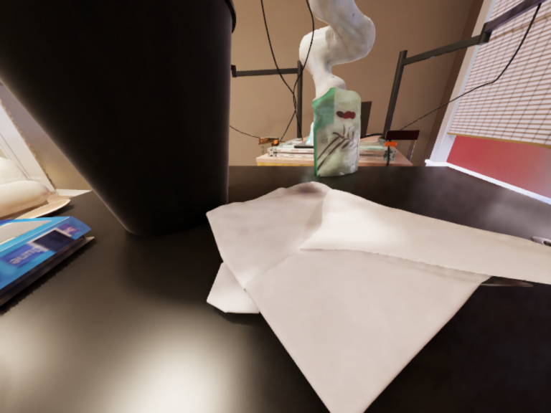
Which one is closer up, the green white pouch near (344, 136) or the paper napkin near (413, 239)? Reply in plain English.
The paper napkin is closer to the camera.
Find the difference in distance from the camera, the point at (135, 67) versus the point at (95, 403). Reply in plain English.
It's 5.1 cm deeper.
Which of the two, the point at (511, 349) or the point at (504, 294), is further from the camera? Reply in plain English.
That's the point at (504, 294).
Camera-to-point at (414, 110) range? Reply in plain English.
142.0 cm.
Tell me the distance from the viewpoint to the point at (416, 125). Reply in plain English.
146.3 cm from the camera.
